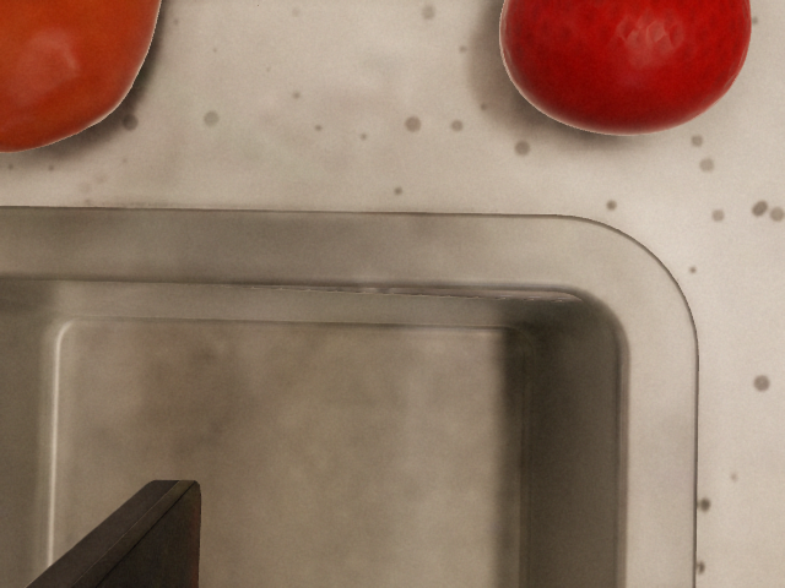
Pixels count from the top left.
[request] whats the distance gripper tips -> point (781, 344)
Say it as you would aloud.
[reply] Eighty millimetres
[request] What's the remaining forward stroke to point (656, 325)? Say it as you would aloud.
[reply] Forty-six millimetres
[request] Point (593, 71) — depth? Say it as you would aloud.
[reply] One hundred eighteen millimetres
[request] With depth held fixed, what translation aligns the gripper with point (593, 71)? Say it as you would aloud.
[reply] Right eighteen millimetres, up sixty-nine millimetres
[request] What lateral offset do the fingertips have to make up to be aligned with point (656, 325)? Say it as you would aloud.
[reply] Right thirty-seven millimetres
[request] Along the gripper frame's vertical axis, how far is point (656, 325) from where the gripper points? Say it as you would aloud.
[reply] Up twenty-seven millimetres
